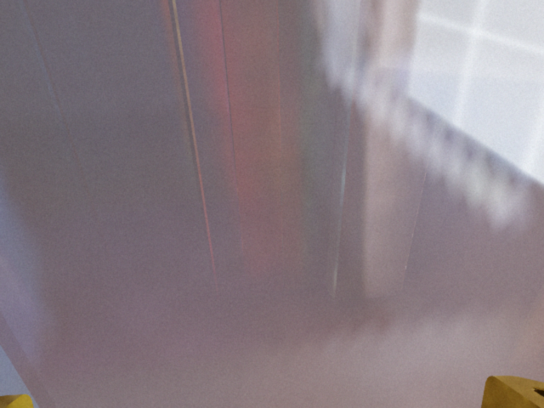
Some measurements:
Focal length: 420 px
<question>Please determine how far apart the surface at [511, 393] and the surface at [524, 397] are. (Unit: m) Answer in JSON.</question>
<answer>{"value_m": 0.005}</answer>
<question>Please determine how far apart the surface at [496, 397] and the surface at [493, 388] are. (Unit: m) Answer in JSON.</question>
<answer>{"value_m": 0.002}</answer>
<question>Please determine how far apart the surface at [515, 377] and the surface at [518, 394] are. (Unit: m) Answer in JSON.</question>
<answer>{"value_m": 0.008}</answer>
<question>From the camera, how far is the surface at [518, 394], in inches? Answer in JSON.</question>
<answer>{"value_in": 3.1}</answer>
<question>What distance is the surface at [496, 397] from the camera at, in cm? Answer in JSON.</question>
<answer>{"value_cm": 8.7}</answer>
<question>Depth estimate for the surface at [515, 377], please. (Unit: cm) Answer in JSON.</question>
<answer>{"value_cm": 8.7}</answer>
